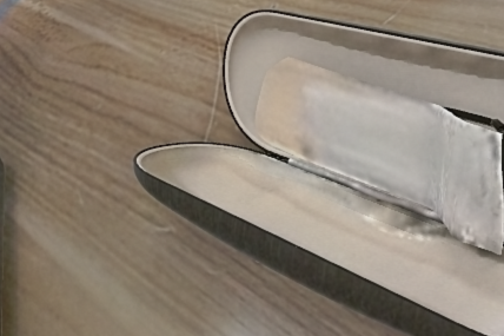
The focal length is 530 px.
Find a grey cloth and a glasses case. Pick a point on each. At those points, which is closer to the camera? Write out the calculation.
Grey cloth: pixel (373, 152), depth ≈ 20.2 cm
Glasses case: pixel (438, 292), depth ≈ 16.0 cm
Depths: 16.0 < 20.2
Closer: glasses case
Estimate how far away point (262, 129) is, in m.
0.24
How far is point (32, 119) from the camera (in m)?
0.31
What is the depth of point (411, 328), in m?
0.13
